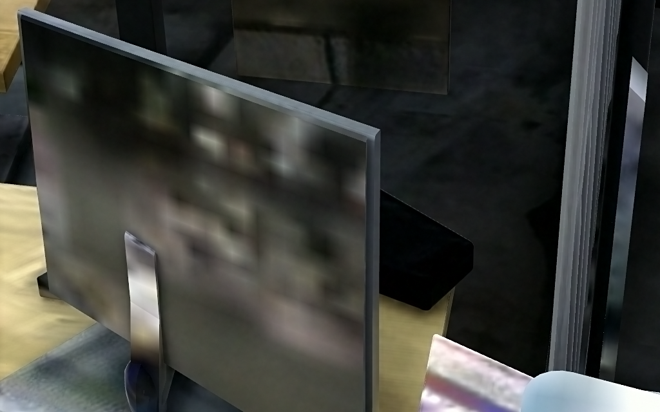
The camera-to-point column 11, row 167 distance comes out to 9.6 feet.
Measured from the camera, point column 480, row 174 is 10.0 feet away.
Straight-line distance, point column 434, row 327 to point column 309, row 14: 4.7 feet.
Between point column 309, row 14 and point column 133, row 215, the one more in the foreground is point column 133, row 215.
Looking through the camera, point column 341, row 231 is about 4.8 feet away.
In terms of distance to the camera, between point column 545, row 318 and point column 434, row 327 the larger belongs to point column 545, row 318.
